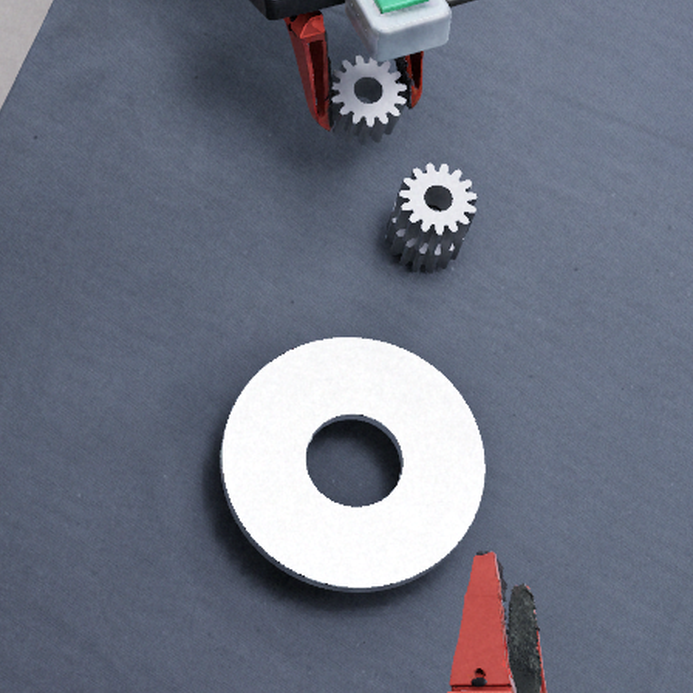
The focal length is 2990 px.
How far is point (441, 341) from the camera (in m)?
1.616
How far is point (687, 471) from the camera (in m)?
1.608
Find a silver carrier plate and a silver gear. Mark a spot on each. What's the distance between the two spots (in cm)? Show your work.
Silver carrier plate: at (254, 471), depth ≈ 153.2 cm
Silver gear: at (361, 73), depth ≈ 159.2 cm
Gap across the image ≈ 21.4 cm
Depth gap = 159.2 - 153.2 = 6.0 cm
Distance = √(gap across the image² + depth gap²) = √(21.4² + 6.0²) = 22.2 cm
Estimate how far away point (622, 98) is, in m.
1.694
